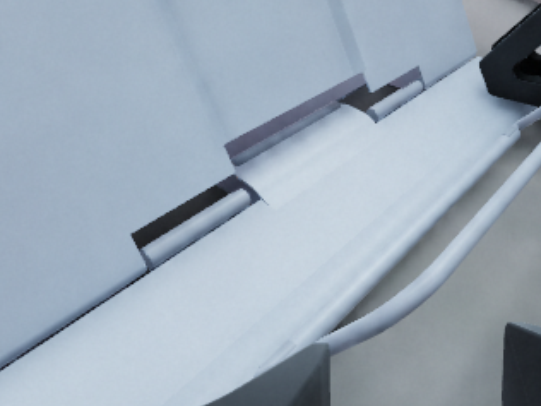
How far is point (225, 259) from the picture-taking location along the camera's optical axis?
0.422ft

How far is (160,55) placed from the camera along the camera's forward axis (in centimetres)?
12.5

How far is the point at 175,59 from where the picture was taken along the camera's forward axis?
0.127 m

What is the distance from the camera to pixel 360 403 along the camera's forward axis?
0.337ft

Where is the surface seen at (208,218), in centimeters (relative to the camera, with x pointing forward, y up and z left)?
(13.4, -0.3, 1.4)

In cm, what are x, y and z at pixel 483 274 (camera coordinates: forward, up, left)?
(12.3, -1.8, -5.4)

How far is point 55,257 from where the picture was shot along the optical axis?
11.4 cm

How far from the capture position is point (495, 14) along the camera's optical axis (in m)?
0.266

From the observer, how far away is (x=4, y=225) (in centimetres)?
10.9

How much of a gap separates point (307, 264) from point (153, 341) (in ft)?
0.121

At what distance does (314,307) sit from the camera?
4.65 inches

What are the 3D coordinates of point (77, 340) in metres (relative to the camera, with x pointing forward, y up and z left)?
(0.115, -0.026, 0.036)

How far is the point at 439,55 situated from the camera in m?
0.191
